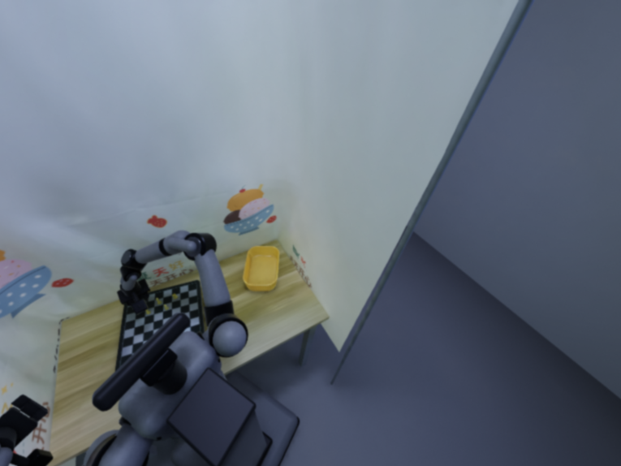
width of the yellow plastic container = 0.18 metres
